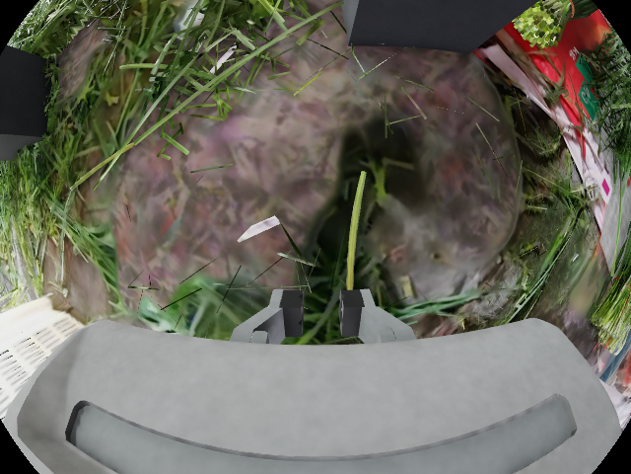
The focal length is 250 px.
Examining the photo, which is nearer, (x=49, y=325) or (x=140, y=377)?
(x=140, y=377)

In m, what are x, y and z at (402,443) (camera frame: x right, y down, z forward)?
(0.020, 0.046, 0.040)

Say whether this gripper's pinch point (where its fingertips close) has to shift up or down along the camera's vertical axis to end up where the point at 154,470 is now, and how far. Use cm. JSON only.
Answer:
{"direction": "down", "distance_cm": 2.1}

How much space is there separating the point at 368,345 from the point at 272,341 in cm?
4.7

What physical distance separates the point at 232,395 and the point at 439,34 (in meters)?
0.30

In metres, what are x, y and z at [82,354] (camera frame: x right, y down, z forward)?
(-0.081, 0.041, 0.053)

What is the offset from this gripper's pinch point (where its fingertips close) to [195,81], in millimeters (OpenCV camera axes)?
(-129, -195, 81)

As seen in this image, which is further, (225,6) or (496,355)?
(225,6)

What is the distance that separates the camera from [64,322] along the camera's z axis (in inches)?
9.32

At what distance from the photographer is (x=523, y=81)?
0.605ft

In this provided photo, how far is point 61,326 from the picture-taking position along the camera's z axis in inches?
8.90

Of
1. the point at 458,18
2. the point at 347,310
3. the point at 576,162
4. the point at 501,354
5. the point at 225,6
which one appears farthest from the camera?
the point at 576,162

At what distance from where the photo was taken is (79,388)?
1.62 inches

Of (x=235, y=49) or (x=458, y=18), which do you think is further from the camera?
(x=235, y=49)

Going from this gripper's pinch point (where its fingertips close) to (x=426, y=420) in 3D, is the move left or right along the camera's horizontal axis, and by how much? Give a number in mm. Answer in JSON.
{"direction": "right", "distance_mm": 24}

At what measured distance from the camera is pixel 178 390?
0.170ft

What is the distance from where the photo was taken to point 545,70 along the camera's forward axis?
0.18 metres

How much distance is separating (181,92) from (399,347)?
0.28m

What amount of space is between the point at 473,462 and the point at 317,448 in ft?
0.12

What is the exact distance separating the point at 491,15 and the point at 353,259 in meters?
0.27

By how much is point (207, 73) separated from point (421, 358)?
291 millimetres

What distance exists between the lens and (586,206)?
0.22 meters

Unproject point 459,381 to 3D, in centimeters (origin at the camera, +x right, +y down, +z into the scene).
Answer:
(4.1, 4.1, 5.4)

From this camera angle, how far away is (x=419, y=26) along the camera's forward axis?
158 millimetres

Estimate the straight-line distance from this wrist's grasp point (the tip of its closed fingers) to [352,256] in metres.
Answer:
0.12

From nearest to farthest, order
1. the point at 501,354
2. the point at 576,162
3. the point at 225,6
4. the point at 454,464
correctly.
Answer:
the point at 454,464
the point at 501,354
the point at 225,6
the point at 576,162

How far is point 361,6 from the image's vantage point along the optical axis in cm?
13.8
